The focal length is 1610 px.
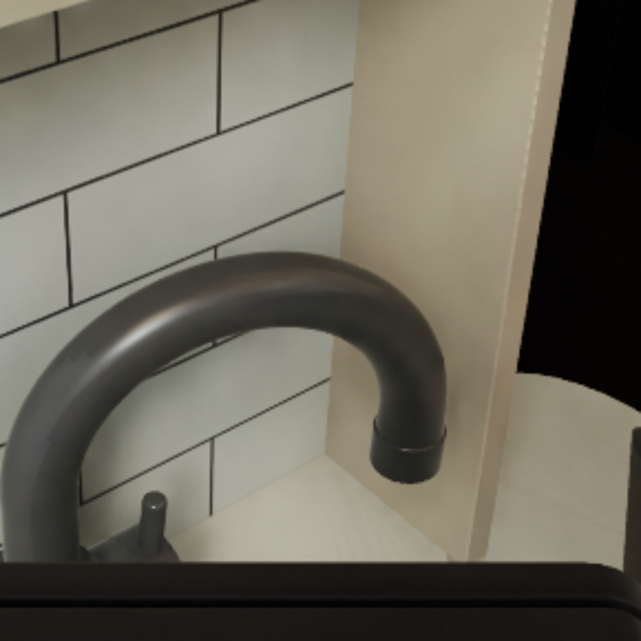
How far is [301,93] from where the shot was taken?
452 millimetres

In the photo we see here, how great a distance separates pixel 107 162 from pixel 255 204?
0.196 ft

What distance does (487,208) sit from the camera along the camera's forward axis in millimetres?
439

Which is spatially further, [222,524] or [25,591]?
[222,524]

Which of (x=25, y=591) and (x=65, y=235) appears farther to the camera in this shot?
(x=65, y=235)

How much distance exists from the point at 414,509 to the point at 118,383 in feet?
0.526

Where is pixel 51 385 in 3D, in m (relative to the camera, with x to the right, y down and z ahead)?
(-0.066, 0.016, 0.393)

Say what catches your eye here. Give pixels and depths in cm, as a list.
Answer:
- tap lever (151, 518): 44.6 cm
- faucet (412, 345): 42.4 cm

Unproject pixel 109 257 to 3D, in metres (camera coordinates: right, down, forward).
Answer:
(-0.057, -0.017, 0.434)

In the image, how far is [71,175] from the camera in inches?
16.15

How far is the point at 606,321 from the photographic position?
153.1cm

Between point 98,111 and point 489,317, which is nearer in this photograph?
point 98,111

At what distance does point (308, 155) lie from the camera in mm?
467

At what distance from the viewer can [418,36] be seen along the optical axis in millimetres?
434

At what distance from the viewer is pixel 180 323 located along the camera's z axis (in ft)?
1.277

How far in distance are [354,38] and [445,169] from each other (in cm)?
4.6

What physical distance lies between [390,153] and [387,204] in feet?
0.056

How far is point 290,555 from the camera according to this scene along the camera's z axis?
514 millimetres
